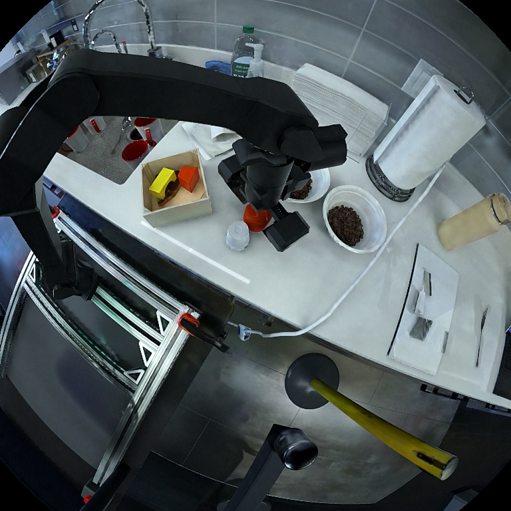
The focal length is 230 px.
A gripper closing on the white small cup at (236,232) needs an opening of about 0.046 meters.
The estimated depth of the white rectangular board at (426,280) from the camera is 0.453 meters.
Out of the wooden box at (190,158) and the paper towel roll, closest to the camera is the paper towel roll.
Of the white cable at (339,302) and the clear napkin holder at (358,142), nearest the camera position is the white cable.
